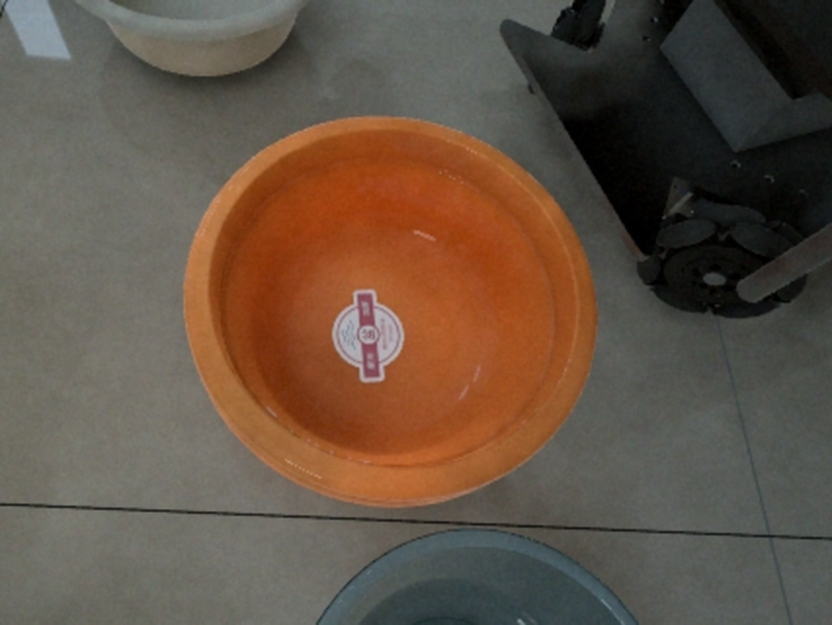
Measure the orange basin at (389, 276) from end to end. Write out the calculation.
True span ≈ 29.4 cm
Edges: (184, 309), (597, 309)
Span in pixels = 597 - 184 = 413 px
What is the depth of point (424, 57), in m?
0.73
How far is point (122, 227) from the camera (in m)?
0.59
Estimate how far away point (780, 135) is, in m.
0.54
